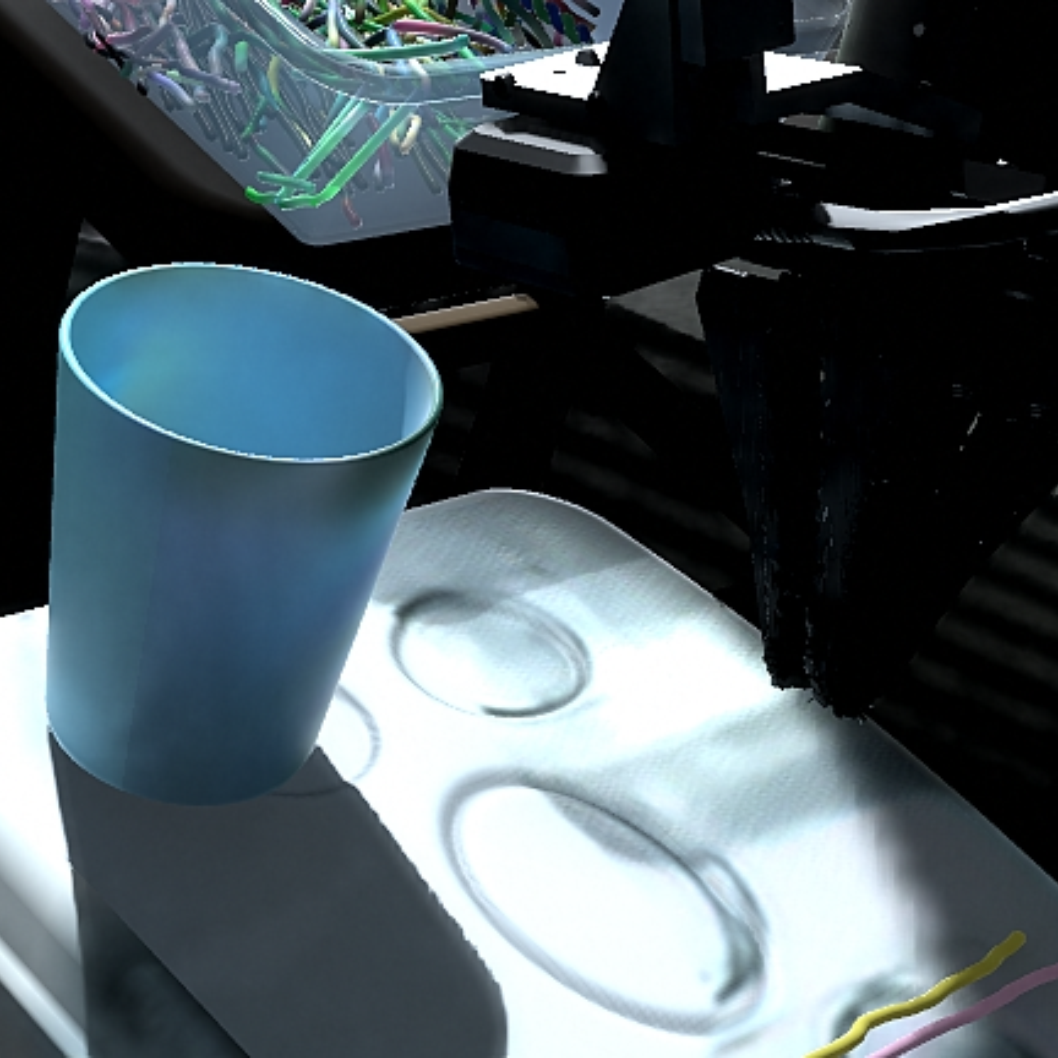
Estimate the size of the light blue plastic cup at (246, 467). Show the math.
True size ≈ 10.7 cm
Edge pixels: (233, 803), (254, 269)
Size in the image = √((254 - 233)² + (803 - 269)²) = 534 px
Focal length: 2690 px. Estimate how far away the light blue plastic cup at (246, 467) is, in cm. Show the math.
Distance = focal length × true size / size in the image = 2690 × 10.7 / 534 = 53.9 cm
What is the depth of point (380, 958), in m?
0.51
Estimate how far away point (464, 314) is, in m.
1.09
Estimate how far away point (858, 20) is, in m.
0.48
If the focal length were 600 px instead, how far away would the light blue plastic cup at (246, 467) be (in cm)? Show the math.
Distance = focal length × true size / size in the image = 600 × 10.7 / 534 = 12.0 cm
